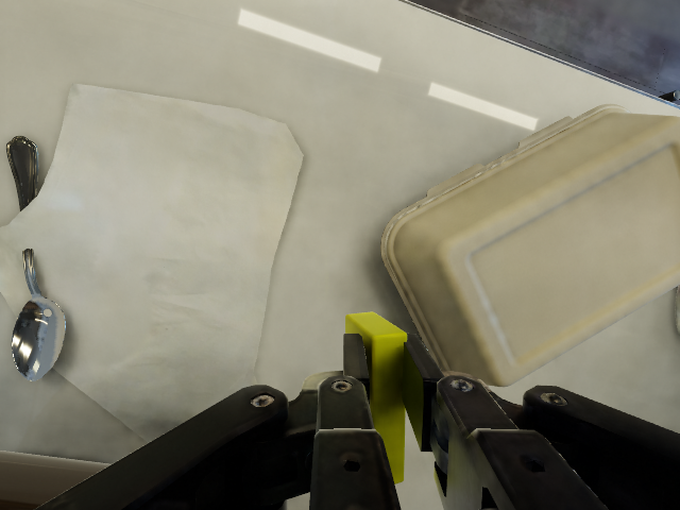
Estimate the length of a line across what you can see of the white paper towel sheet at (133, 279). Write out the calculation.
Real size ~ 24.9 cm
Endpoints: (108, 410), (170, 97)
Apparent size = sqrt((170 - 108)**2 + (410 - 97)**2) = 319 px
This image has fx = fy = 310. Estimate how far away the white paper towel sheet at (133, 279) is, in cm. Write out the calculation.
Depth = focal length * real size / apparent size = 310 * 24.9 / 319 = 24.2 cm
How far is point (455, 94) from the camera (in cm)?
25.9
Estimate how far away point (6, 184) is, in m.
0.222
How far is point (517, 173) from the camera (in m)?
0.220
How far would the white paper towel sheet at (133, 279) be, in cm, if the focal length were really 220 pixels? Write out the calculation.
Depth = focal length * real size / apparent size = 220 * 24.9 / 319 = 17.2 cm
